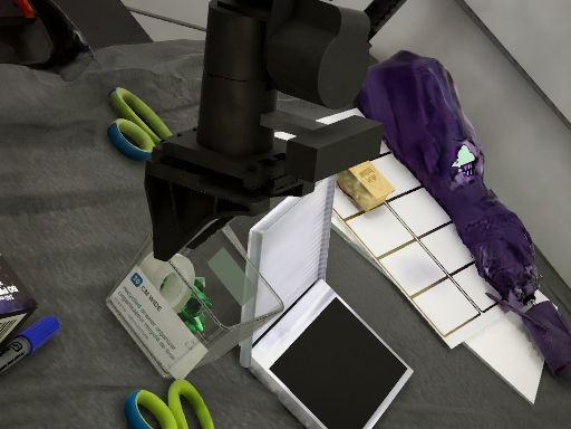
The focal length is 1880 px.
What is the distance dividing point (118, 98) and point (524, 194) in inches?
24.05

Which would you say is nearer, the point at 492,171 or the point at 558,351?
the point at 558,351

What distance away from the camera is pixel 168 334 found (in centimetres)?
146.1

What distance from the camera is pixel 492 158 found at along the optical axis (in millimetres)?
2154

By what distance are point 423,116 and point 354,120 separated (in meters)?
0.651

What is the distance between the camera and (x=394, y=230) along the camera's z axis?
1918mm

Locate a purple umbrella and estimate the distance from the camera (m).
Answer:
(412, 131), 2.012 m

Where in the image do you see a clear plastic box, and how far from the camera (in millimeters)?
(154, 308), 1463 millimeters

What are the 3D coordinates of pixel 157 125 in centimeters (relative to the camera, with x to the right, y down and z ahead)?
(-11.8, -8.2, 173.3)

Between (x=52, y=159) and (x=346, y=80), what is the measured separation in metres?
0.371

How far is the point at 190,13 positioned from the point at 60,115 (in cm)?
71.4

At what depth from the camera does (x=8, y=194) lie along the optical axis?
1.500m

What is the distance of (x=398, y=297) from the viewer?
1840 mm

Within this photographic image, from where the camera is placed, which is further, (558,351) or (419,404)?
(558,351)

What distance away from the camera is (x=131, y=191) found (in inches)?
64.41

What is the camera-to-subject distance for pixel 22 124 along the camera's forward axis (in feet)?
5.188

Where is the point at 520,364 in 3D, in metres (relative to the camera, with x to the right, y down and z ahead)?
(0.238, 0.152, 1.907)

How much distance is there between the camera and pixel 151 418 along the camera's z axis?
4.702ft

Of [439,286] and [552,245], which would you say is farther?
[552,245]
